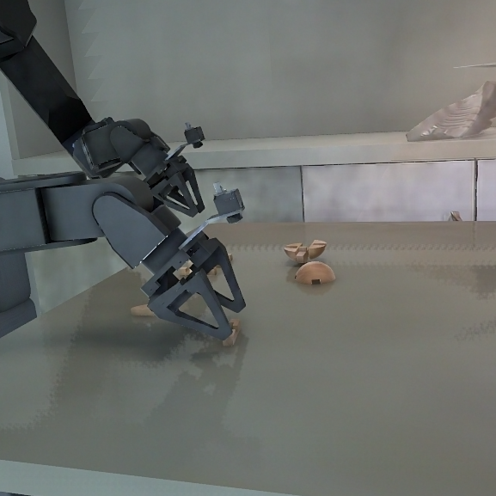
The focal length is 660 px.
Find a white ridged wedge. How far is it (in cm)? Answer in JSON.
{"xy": [438, 124], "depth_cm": 142.1}
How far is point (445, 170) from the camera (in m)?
1.39
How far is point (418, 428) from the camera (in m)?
0.53
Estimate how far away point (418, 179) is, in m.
1.41
